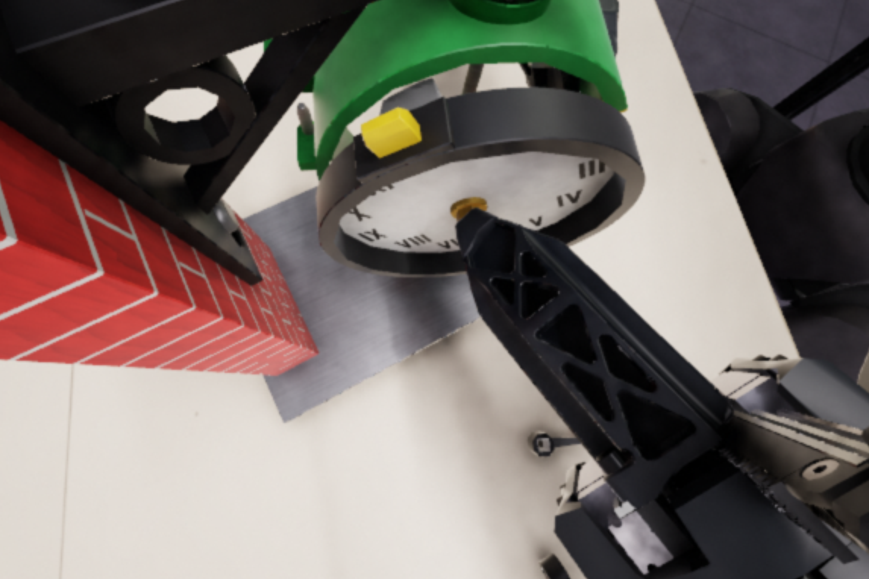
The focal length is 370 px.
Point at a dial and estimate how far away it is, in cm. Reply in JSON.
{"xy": [399, 208], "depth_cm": 11.6}
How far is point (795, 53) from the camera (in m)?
1.276
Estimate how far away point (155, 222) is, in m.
0.073
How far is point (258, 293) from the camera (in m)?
0.129
